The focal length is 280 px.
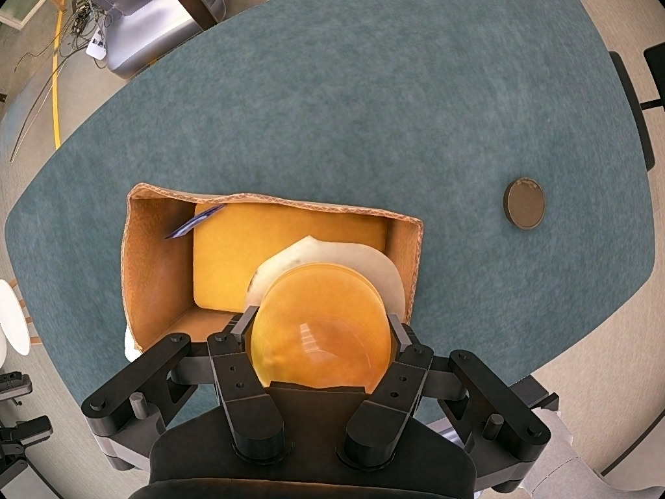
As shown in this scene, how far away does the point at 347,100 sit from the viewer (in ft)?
1.039

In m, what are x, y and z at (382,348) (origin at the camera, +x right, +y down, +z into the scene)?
(0.021, 0.042, 0.113)

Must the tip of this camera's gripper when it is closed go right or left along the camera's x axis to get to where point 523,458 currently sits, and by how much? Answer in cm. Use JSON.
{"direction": "right", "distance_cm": 5.9}

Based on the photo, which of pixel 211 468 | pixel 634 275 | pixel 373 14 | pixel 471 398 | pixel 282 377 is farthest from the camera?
pixel 634 275

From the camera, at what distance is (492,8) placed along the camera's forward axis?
0.281 m

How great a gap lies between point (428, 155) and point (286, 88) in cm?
19.7

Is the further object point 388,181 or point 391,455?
point 388,181

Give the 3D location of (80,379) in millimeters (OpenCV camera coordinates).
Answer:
(-560, 288, 402)

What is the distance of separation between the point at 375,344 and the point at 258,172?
28.2 cm

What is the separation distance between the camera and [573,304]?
35.9cm

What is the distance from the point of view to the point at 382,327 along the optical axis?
0.119 meters

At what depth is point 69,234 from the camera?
0.349 meters

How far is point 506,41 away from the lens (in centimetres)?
29.2

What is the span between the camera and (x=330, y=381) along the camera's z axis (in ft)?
0.348

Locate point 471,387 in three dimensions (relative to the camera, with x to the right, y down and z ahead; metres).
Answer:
(0.049, 0.048, 0.083)

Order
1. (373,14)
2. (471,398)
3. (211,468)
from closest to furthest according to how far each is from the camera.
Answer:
(211,468), (471,398), (373,14)

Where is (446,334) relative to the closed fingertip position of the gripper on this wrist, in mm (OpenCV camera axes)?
(167, 77, 215)

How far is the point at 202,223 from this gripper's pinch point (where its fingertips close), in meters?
0.195

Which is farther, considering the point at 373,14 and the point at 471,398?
the point at 373,14

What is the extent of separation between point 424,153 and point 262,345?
1.000 feet

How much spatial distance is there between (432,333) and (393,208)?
0.181 m

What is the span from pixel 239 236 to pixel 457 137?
0.957 ft

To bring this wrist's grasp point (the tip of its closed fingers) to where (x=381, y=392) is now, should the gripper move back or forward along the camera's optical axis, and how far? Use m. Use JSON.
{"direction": "back", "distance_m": 0.079}

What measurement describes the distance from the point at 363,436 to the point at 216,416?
4.0 centimetres

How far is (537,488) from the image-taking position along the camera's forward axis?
25.2 cm

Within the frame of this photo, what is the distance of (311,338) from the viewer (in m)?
0.104
